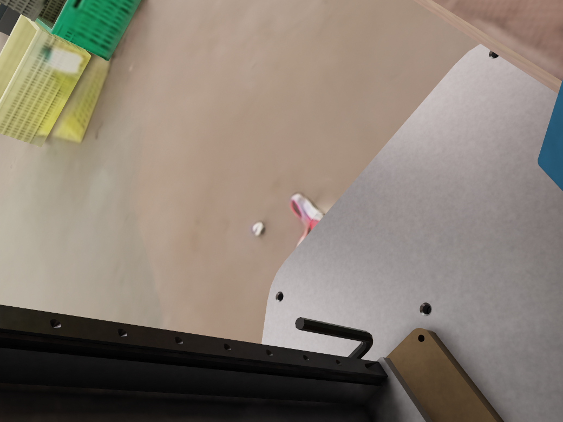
The gap from the gripper tips to the surface at <303, 353> is around 37.0 centimetres.
The end effector points straight at the surface at <227, 399> after shifting 2.5 centimetres to the left and 28.9 centimetres down.
Only counting the approach direction, the surface at <227, 399> is forward of the fingertip plane by 18.3 centimetres.
